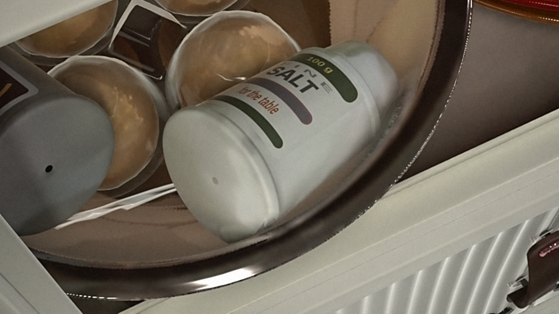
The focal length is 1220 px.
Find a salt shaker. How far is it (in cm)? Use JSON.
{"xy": [278, 146], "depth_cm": 33.4}
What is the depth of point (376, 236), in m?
0.372
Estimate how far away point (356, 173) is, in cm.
34.4
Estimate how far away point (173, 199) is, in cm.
41.8
